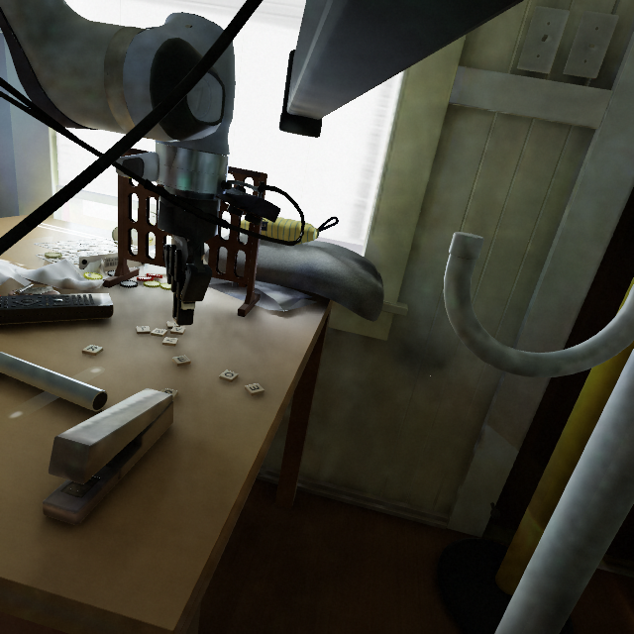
Query: Estimate depth: the surface at 478,169.
Result: 99.0 centimetres.
Query: Estimate depth: the surface at 399,234.
Result: 104.6 centimetres.
Query: Estimate depth: the black remote control at 11,310.
Result: 56.2 centimetres.
Query: Estimate depth: the surface at 500,462.
Result: 121.6 centimetres.
